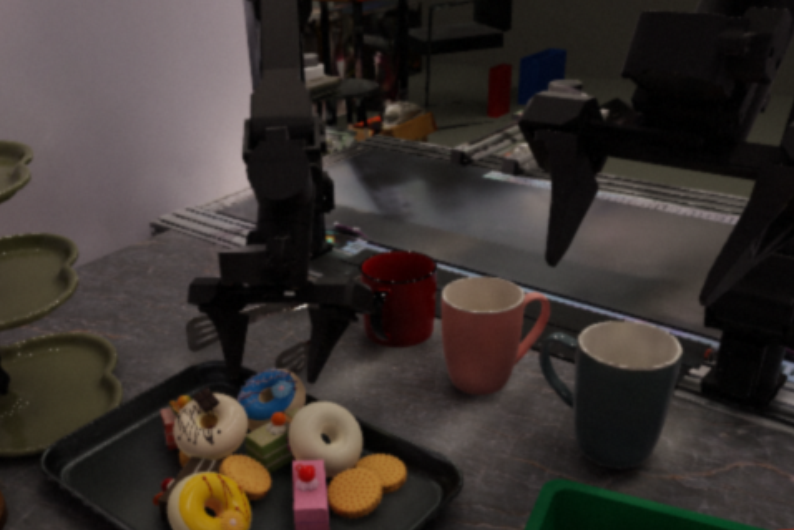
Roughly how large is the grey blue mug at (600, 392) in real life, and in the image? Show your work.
Real size ~ 12.4 cm
Opposite edges: (585, 455), (619, 320)
Size in the image = sqrt((619 - 585)**2 + (455 - 320)**2) = 139 px
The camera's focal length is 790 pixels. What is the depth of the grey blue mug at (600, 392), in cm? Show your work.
Distance = focal length * real size / size in the image = 790 * 12.4 / 139 = 70.5 cm
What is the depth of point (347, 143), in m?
1.726
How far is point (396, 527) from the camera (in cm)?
65.9
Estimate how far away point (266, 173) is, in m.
0.704
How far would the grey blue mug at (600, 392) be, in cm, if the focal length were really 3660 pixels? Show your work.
Distance = focal length * real size / size in the image = 3660 * 12.4 / 139 = 326.5 cm
